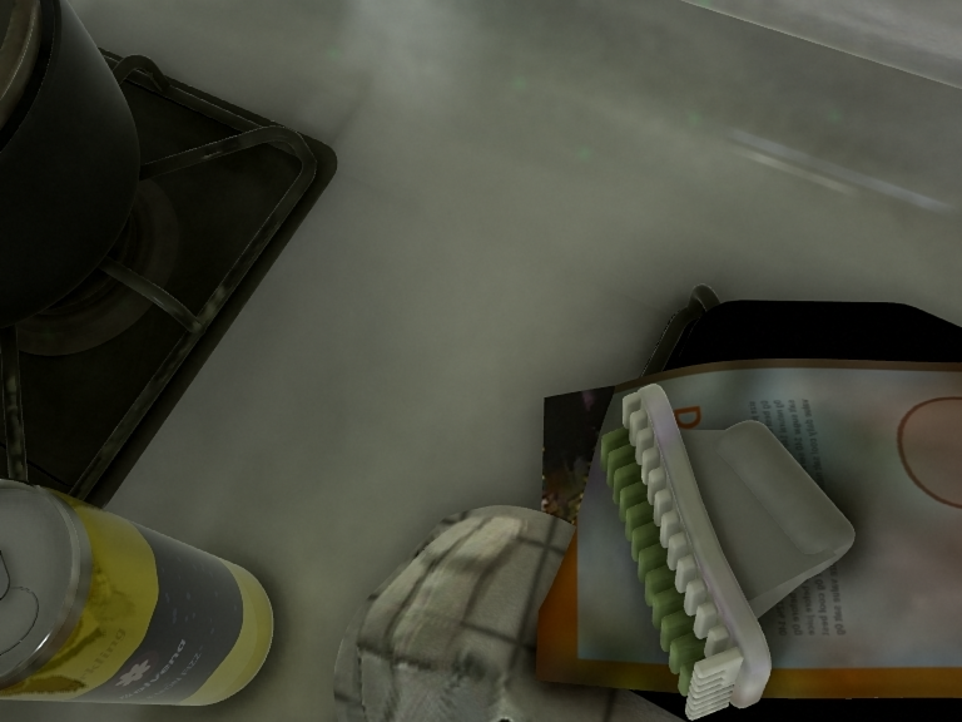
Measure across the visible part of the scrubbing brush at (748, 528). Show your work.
Actual size ≈ 6.2 cm
Edge pixels: (639, 565), (831, 501)
Size in the image = √((831 − 639)² + (565 − 501)²) = 202 px
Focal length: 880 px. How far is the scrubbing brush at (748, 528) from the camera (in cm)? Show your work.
Depth = focal length × actual size ÷ size in the image = 880 × 6.2 ÷ 202 = 27.0 cm
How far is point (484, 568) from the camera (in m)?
0.305
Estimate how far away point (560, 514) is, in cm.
31.7
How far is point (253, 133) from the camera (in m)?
0.410
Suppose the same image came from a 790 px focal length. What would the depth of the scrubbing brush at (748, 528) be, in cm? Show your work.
Depth = focal length × actual size ÷ size in the image = 790 × 6.2 ÷ 202 = 24.2 cm
